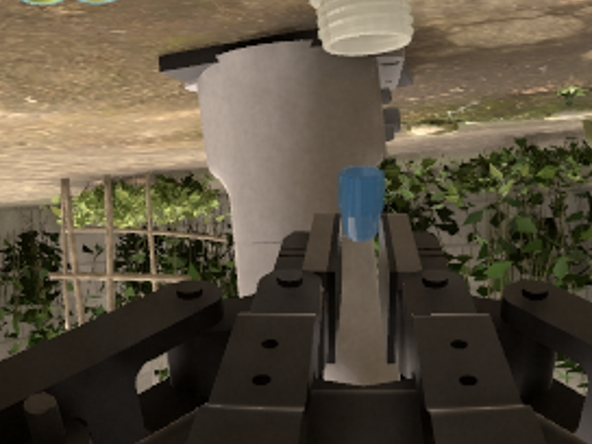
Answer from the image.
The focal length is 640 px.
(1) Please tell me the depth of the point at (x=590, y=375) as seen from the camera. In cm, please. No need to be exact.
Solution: 9 centimeters.
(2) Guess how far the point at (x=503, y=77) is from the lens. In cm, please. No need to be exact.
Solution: 68 centimeters.
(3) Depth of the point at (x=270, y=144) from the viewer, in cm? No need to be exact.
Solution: 45 centimeters.
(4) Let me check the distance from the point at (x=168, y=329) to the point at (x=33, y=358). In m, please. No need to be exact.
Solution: 0.02 meters.
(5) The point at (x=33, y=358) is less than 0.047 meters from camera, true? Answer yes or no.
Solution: No.
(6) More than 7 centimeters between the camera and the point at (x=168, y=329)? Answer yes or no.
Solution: Yes.
